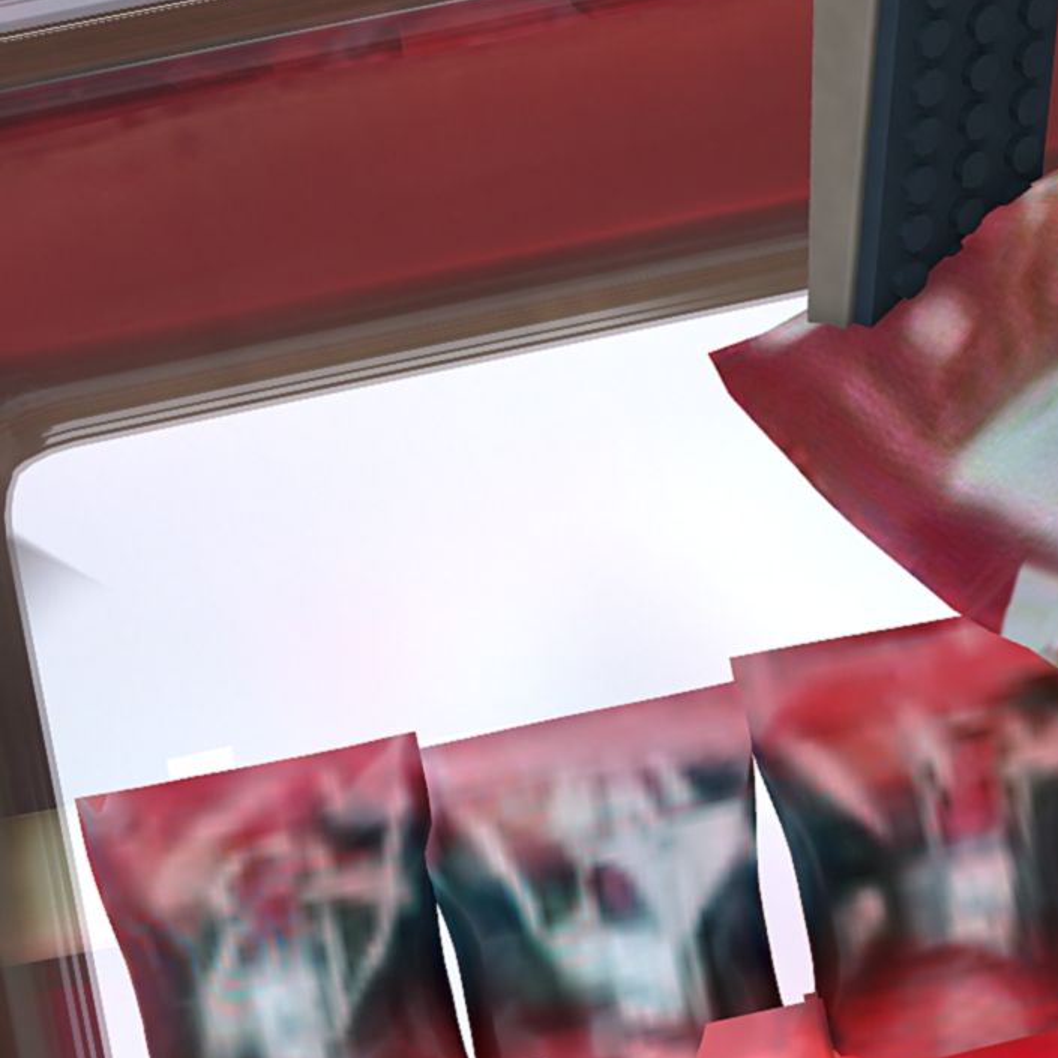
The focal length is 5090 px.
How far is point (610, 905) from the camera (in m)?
0.598
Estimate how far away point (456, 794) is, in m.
0.606
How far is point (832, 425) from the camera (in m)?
0.396
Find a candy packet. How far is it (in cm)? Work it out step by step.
Pixel: (622, 964)
Opposite edges: (453, 944), (759, 881)
Apparent span = √((759 − 453)² + (944 − 881)²) = 312 px
True span ≈ 3.7 cm
Distance = focal length × true span / apparent span = 5090 × 3.7 / 312 = 60.4 cm
